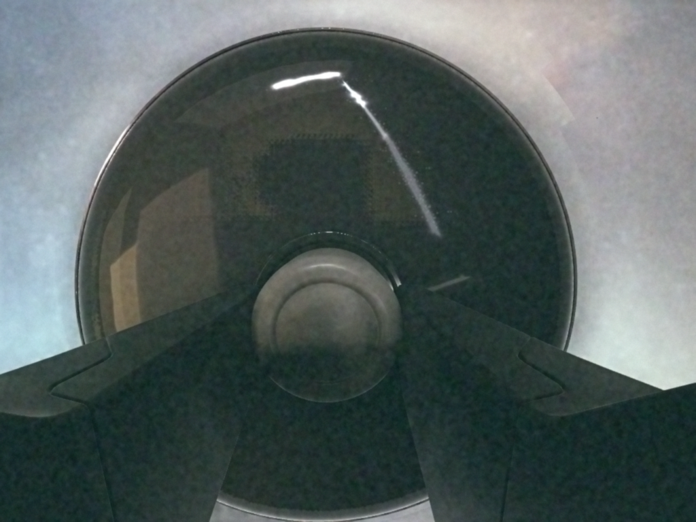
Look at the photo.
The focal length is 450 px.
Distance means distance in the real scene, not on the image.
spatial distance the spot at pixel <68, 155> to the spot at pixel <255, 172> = 5.9 centimetres.
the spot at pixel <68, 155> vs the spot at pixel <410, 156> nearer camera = The spot at pixel <410, 156>.
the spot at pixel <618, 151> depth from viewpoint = 10.9 centimetres.
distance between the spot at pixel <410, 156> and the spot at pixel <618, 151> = 5.6 centimetres.
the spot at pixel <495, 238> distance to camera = 9.4 centimetres.
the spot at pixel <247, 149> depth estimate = 9.0 centimetres.
